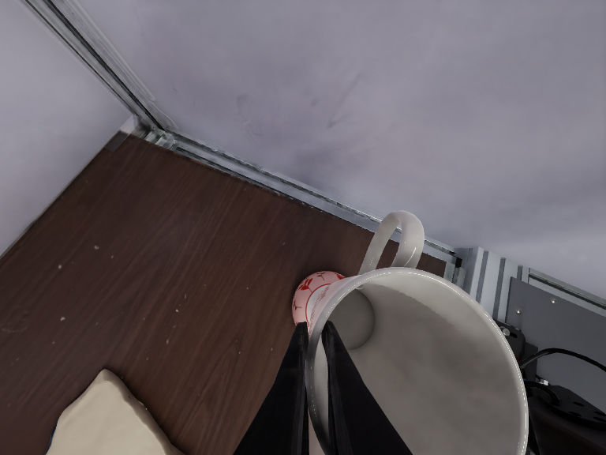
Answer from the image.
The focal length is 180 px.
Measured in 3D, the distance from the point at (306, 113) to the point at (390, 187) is 17.0 cm.
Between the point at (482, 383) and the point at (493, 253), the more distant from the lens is the point at (493, 253).
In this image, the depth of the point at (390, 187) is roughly 29.4 cm.
